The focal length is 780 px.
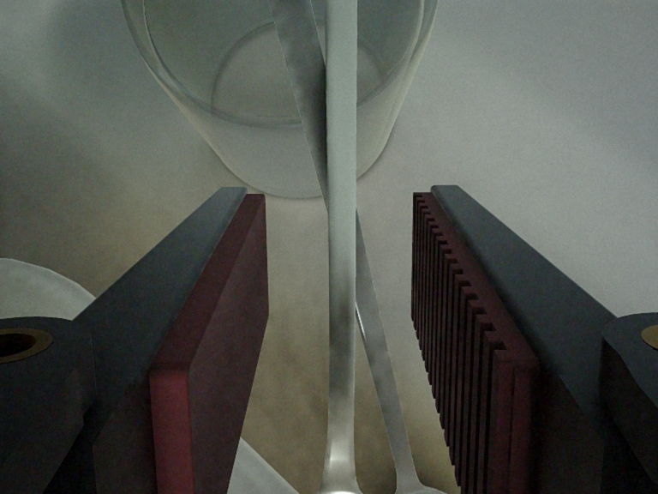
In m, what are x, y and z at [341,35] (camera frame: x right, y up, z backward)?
(0.003, 0.048, -0.176)

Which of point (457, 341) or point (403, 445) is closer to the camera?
point (457, 341)

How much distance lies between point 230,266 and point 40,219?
0.23m

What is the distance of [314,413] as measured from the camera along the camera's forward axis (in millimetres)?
280

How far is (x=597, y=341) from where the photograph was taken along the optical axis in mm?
61

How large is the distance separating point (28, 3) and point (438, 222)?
0.25m

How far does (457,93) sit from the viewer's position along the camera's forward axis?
0.29 meters

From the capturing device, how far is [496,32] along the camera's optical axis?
0.30 m

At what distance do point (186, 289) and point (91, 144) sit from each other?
0.23 meters

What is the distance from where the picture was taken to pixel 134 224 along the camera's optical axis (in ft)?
0.95

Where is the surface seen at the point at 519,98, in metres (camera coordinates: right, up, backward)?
(0.072, 0.056, -0.295)

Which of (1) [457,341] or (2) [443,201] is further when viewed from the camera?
(2) [443,201]

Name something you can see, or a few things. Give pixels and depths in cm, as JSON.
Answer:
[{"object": "long steel spoon", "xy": [339, 177], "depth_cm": 16.9}]

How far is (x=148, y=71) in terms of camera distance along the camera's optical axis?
29.8 cm

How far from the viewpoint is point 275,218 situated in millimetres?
290

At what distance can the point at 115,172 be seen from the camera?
0.29 metres

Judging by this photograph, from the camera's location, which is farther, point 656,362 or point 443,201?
point 443,201

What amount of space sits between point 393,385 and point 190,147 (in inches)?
5.19
